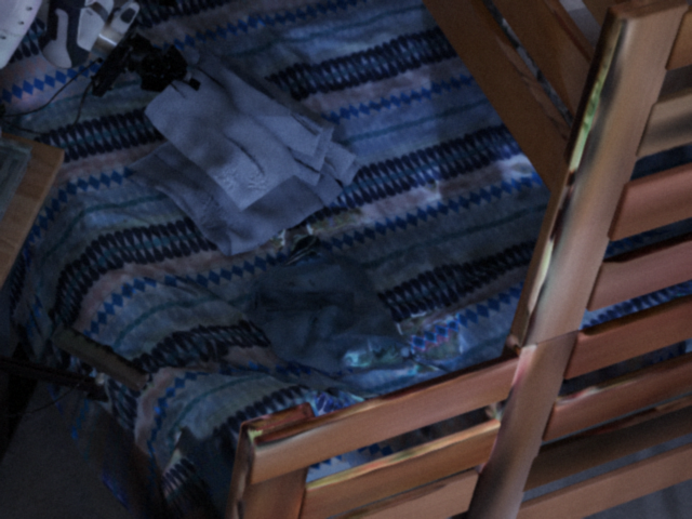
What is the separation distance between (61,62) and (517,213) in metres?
1.007

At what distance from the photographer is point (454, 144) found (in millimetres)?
4907

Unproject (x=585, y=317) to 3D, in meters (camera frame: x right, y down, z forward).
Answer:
(0.470, 0.113, 4.559)

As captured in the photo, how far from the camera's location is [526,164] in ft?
16.019

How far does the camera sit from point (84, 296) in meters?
4.570

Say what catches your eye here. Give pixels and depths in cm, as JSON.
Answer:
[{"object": "folded cloth", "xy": [285, 173], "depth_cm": 457.1}, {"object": "dark cloth", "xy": [331, 328], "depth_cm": 449.6}]

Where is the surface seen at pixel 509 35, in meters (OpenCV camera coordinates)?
(0.278, -0.381, 3.944)

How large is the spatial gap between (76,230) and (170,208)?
0.197 metres

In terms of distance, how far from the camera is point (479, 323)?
4.573 m

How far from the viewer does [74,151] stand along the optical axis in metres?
4.759

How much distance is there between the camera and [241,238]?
183.00 inches

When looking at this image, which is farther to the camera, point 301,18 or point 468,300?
point 301,18

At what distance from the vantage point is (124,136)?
4.810 m

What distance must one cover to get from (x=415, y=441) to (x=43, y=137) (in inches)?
41.35

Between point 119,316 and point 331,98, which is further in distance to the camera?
point 331,98

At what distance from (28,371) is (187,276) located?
0.710 meters

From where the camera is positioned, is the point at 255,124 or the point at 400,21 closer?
the point at 255,124

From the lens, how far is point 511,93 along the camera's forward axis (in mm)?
3946
